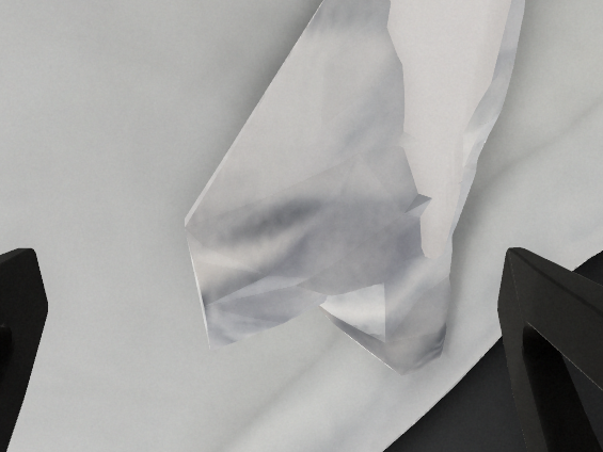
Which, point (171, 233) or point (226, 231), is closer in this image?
point (226, 231)

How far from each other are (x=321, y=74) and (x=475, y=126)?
0.03m

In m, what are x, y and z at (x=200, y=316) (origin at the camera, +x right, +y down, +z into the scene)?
(-0.027, 0.024, 0.184)

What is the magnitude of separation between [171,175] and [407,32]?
0.06 metres

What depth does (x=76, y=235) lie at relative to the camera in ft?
0.51

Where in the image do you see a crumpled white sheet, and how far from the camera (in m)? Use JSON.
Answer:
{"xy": [318, 212], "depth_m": 0.129}

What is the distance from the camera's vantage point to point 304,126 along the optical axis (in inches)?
4.69

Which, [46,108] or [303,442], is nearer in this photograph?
[46,108]

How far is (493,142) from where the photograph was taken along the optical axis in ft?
0.48

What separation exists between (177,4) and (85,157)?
0.04 meters

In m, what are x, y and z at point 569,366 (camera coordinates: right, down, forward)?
(0.056, 0.029, 0.144)

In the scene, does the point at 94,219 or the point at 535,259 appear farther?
the point at 94,219

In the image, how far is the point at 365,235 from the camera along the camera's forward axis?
0.14 meters

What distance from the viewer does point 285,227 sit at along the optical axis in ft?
0.42

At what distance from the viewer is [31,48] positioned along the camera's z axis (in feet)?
0.40

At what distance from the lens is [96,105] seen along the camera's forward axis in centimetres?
13.1

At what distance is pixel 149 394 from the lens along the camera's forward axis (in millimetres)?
212

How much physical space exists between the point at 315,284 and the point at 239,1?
5.7 cm
